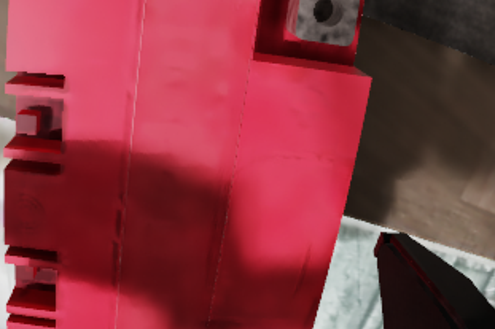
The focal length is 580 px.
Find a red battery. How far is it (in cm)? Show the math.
Position in the image: (62, 188)
Opposite edges: (5, 167), (348, 192)
Size in the image = sqrt((348 - 5)**2 + (192 - 167)**2) = 344 px
Real size ~ 6.9 cm
Depth = focal length * real size / size in the image = 580 * 6.9 / 344 = 11.6 cm
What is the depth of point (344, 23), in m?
0.103
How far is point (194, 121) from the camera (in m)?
0.108
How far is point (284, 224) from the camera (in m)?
0.116
